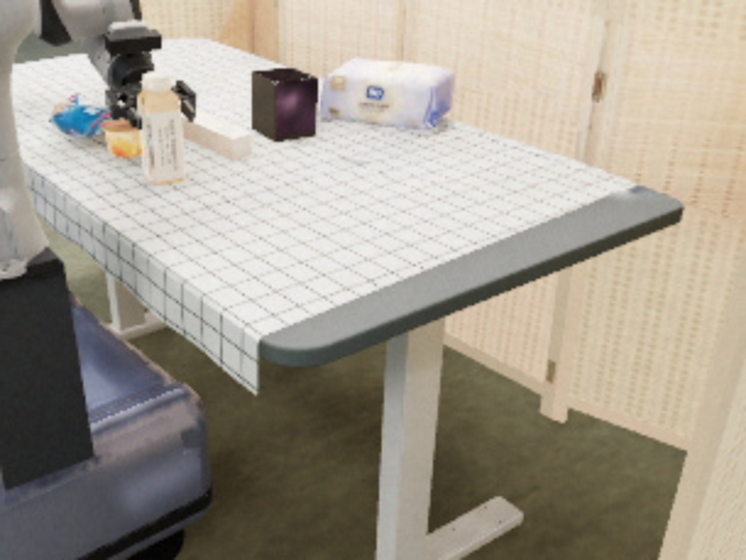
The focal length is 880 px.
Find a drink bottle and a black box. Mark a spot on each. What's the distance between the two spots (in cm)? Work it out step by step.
Drink bottle: at (155, 160), depth ≈ 140.5 cm
Black box: at (292, 106), depth ≈ 158.4 cm
Offset across the image ≈ 25.5 cm
Depth offset = 158.4 − 140.5 = 17.9 cm
Straight-line distance = √(offset across the image² + depth offset²) = √(25.5² + 17.9²) = 31.2 cm
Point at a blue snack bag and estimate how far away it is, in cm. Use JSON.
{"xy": [74, 125], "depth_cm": 161.4}
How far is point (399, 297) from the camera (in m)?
1.093
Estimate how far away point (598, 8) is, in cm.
164.2
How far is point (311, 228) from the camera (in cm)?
127.5
